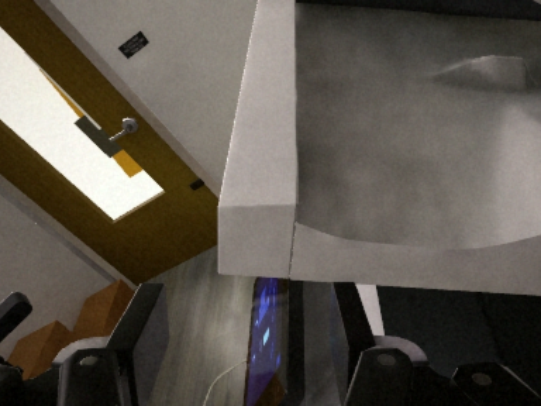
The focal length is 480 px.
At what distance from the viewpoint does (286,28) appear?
0.30 metres

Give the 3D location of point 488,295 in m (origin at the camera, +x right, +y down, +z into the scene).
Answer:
(0.207, 0.088, 0.458)

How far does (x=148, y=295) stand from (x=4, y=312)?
2.194 ft

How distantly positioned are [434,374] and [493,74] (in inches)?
10.23

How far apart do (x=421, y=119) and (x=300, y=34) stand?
0.16 metres

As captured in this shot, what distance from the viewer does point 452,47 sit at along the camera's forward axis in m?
0.39

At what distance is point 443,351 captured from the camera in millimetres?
448

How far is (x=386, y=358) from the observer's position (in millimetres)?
106

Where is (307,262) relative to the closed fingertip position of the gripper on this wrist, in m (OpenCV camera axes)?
(0.021, -0.010, 0.029)

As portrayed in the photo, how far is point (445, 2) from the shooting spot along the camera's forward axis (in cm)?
44.9

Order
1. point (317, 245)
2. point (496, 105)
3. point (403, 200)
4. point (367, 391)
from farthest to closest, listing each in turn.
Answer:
point (496, 105) → point (403, 200) → point (317, 245) → point (367, 391)

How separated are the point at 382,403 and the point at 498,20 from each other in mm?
456

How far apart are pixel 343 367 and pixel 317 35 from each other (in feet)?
1.04

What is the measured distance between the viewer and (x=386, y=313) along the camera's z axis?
51.7cm

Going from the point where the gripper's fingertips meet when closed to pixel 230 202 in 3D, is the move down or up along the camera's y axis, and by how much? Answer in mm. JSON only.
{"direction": "up", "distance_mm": 33}

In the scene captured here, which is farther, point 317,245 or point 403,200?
point 403,200

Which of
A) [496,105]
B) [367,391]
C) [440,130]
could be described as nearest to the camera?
[367,391]

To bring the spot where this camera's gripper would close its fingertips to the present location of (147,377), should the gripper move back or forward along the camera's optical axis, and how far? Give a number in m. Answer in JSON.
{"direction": "back", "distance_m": 0.028}

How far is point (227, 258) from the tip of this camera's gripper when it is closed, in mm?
33

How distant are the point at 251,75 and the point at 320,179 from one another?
0.276ft

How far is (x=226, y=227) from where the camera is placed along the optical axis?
0.18 meters

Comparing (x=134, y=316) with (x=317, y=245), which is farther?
(x=317, y=245)

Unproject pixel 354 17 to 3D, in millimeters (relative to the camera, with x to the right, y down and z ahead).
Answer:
(74, -164, 428)

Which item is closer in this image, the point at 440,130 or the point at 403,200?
the point at 403,200

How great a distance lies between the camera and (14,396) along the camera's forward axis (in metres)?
0.10

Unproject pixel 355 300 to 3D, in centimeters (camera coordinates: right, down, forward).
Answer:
(2.4, 2.7, 13.6)

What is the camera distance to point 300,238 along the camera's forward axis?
0.18 m
